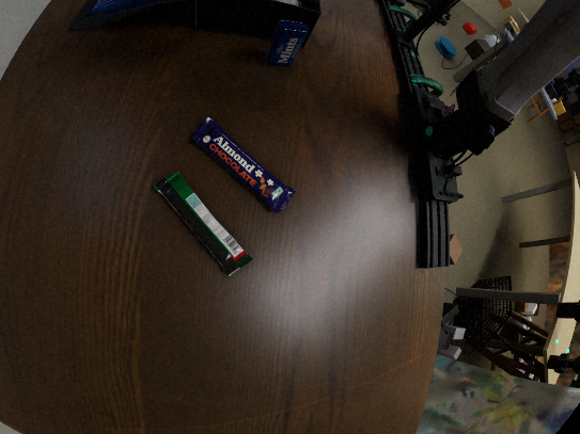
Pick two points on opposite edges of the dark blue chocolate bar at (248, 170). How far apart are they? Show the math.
True size ≈ 14.1 cm
Endpoints: (199, 127), (287, 204)
Size in the image = √((287 - 199)² + (204 - 127)²) = 117 px
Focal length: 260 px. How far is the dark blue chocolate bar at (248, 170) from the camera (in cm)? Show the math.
Distance = focal length · true size / size in the image = 260 · 14.1 / 117 = 31.3 cm
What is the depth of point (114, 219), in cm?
26.2
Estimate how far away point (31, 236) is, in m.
0.226
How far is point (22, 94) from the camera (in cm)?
25.2
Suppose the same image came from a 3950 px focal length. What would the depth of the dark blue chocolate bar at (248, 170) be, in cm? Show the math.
Distance = focal length · true size / size in the image = 3950 · 14.1 / 117 = 476.0 cm
